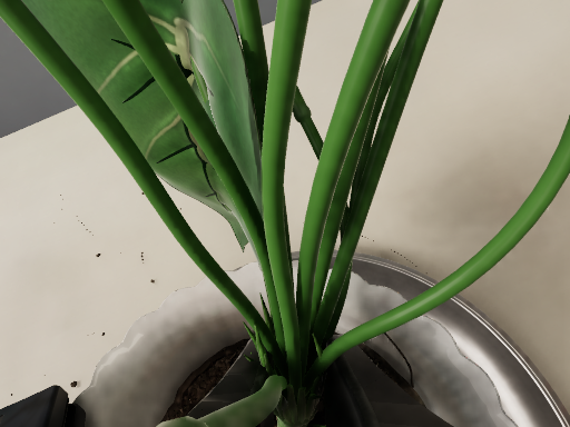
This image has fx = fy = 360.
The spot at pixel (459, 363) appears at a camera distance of 3.6 inches.
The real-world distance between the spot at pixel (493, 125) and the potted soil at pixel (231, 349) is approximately 7.9 inches.
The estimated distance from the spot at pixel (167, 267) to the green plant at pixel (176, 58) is 6.7 inches.
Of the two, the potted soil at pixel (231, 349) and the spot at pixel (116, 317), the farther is the spot at pixel (116, 317).
